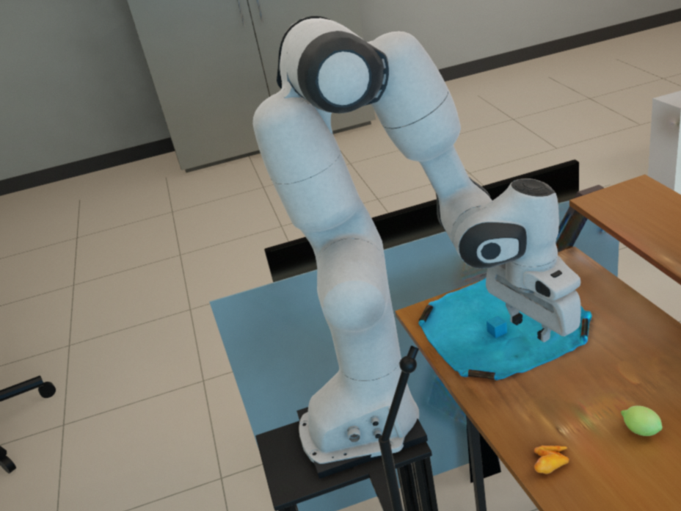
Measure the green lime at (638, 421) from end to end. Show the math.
Physical span ≈ 5.1 cm
Opposite edges: (627, 426), (658, 414)
Apparent span = √((658 − 627)² + (426 − 414)²) = 33 px
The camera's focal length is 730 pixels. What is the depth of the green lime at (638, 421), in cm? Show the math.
Depth = focal length × physical span ÷ apparent span = 730 × 5.1 ÷ 33 = 112.8 cm
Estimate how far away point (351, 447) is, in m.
1.290
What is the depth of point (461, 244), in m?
1.181
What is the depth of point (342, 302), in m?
1.058
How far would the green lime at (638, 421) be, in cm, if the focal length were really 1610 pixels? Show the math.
Depth = focal length × physical span ÷ apparent span = 1610 × 5.1 ÷ 33 = 248.8 cm
